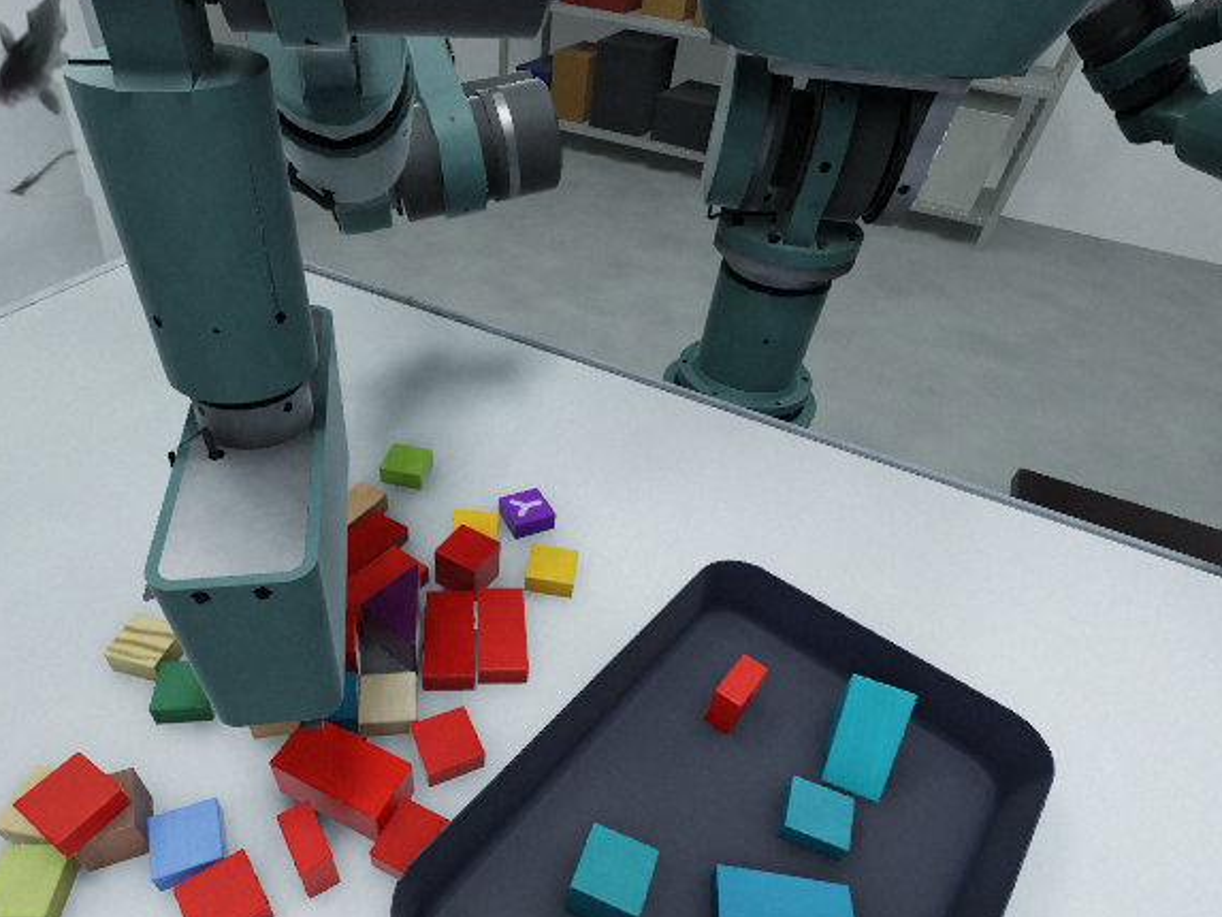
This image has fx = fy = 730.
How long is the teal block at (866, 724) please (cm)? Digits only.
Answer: 5.6
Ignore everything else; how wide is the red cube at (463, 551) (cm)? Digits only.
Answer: 3.8
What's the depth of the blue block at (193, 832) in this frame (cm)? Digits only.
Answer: 31.9
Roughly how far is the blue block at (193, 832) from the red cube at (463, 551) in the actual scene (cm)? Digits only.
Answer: 19.8
